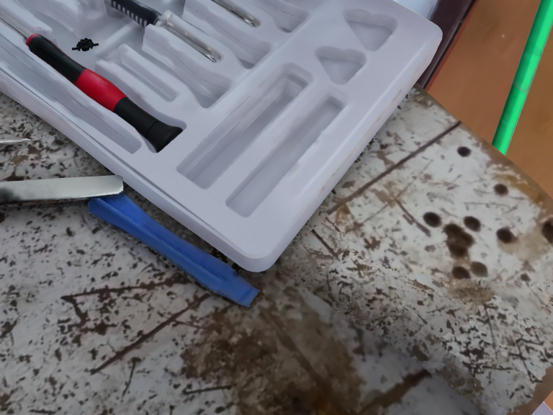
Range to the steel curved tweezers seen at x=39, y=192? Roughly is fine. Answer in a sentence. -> The steel curved tweezers seen at x=39, y=192 is at a depth of 0.22m.
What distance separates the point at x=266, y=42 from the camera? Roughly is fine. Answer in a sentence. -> The z-distance from the camera to the point at x=266, y=42 is 0.28m.
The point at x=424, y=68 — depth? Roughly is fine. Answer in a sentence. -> From the lens, the point at x=424, y=68 is about 0.30m away.
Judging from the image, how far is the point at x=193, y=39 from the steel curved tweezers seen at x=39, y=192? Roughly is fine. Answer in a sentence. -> Taking depth into account, the point at x=193, y=39 and the steel curved tweezers seen at x=39, y=192 are 0.11m apart.
